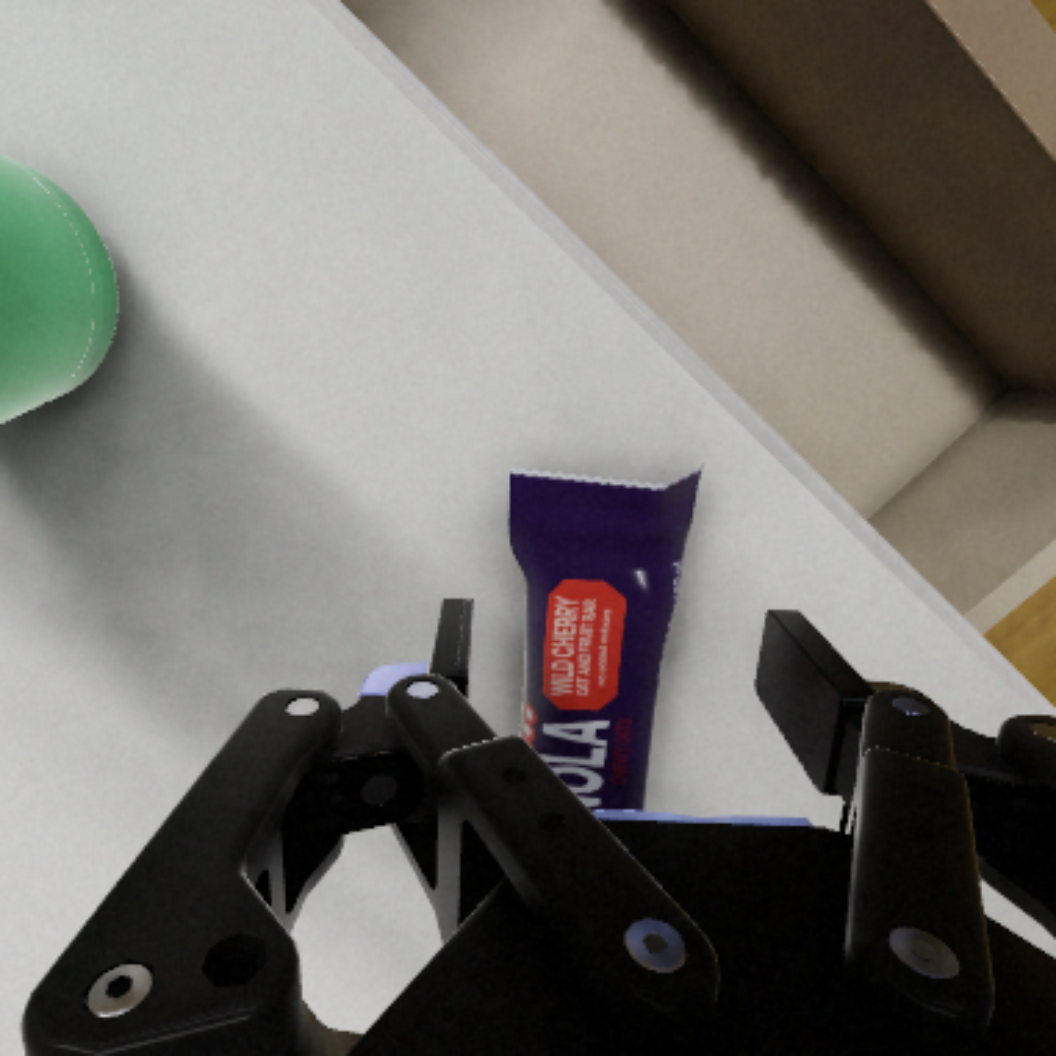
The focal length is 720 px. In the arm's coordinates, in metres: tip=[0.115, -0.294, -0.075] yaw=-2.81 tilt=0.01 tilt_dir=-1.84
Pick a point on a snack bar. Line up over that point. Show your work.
Snack bar: at (580, 547)
Going straight down, the gripper lands at: (602, 606)
Error right in the image ≈ -0.006 m
Error up in the image ≈ 0.015 m
Image right, in the arm's axes = (cos(yaw), sin(yaw)) = (cos(-2.81), sin(-2.81)) = (-0.946, -0.326)
Image up, in the arm's axes = (-sin(yaw), cos(yaw)) = (0.326, -0.946)
Move = error right × image right + error up × image up = -0.006 × (-0.946, -0.326) + 0.015 × (0.326, -0.946) = (0.011, -0.012) m
Target = tip + move = (0.115, -0.294) + (0.011, -0.012) = (0.126, -0.306) m
Distance to move = √(0.011² + (-0.012)²) = 0.016 m
Lined up before moving (within 0.02 m)? 0.016 < 0.02, so yes
